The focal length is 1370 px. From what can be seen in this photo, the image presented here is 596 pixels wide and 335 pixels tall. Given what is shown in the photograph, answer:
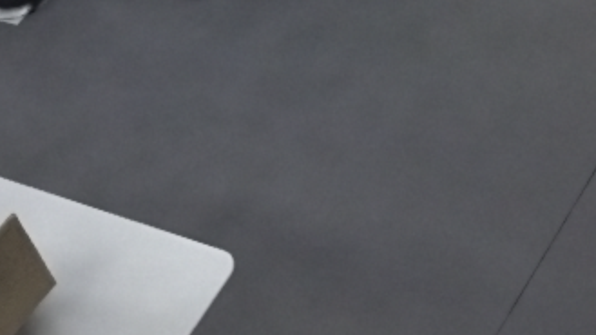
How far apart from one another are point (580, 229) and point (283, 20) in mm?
1174

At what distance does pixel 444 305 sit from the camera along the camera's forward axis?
9.677ft

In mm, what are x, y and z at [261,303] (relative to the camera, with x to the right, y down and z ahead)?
(-83, 311, 3145)

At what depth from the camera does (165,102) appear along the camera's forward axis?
3.74 m

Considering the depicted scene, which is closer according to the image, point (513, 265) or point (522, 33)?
point (513, 265)

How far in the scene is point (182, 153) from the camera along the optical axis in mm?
3580

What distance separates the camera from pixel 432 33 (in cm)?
351.3

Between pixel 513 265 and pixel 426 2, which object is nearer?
pixel 513 265

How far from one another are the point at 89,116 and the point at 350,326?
3.873 feet

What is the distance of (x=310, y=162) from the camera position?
11.088 feet

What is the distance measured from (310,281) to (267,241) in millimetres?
185

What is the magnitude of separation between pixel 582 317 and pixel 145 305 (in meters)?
1.03

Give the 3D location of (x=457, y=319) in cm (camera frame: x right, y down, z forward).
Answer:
(33.6, 32.1, 291.3)

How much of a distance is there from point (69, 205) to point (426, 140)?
113.8cm

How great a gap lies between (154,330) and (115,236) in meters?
0.23

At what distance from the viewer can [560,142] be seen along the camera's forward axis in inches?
122.87

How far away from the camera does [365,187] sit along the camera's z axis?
3257 mm

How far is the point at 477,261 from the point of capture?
2.99 metres

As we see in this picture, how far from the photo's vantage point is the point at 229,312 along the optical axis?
316.5cm

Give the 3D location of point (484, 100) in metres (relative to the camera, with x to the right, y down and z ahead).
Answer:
(0.444, -0.160, 3.293)
